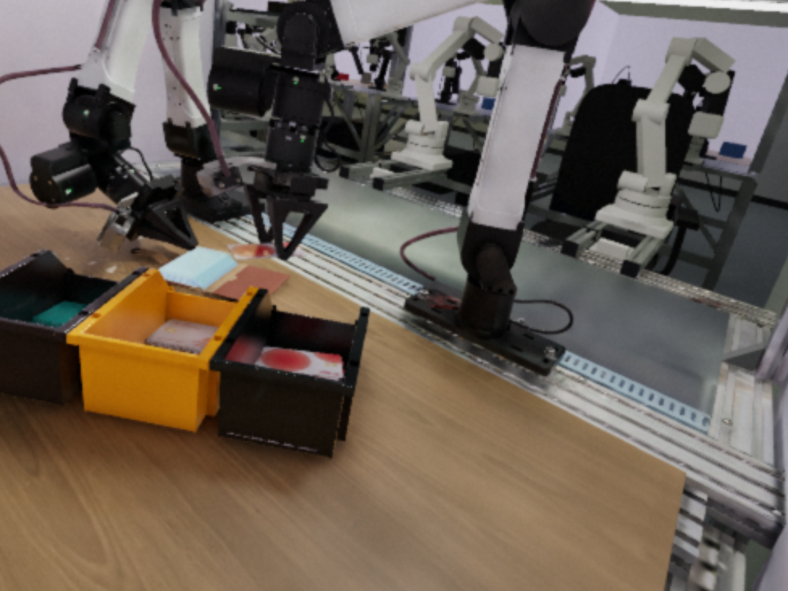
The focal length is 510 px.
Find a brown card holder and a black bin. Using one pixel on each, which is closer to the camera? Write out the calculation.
Brown card holder: pixel (223, 273), depth ≈ 72.4 cm
Black bin: pixel (270, 412), depth ≈ 42.6 cm
Comparison: 42.6 < 72.4
Answer: black bin
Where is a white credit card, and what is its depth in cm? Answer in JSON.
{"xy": [194, 335], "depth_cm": 54.8}
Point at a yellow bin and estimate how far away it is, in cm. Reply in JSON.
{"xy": [110, 360], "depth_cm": 42.5}
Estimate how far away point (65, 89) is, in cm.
102.8
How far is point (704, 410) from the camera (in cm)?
59.1
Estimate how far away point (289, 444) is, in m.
0.435
